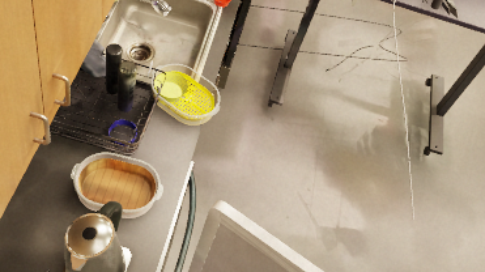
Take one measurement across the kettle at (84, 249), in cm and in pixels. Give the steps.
True span ≈ 15.1 cm
Edges: (64, 251), (121, 248)
Span in the image = √((121 − 64)² + (251 − 248)²) = 57 px
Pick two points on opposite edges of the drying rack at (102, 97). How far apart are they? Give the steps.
True span ≈ 28.9 cm
Edges: (90, 145), (125, 60)
Span in the image = √((125 − 90)² + (145 − 60)²) = 92 px
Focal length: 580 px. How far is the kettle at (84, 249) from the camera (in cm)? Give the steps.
Distance = focal length × true span ÷ span in the image = 580 × 15.1 ÷ 57 = 153.6 cm
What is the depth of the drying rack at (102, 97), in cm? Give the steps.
Distance = focal length × true span ÷ span in the image = 580 × 28.9 ÷ 92 = 182.2 cm
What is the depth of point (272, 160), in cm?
299.6
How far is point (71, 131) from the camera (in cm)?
178.4
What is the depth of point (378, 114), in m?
3.36
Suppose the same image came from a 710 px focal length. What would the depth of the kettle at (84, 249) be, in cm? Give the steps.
Distance = focal length × true span ÷ span in the image = 710 × 15.1 ÷ 57 = 188.1 cm
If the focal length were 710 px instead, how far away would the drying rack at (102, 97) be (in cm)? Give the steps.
Distance = focal length × true span ÷ span in the image = 710 × 28.9 ÷ 92 = 223.0 cm
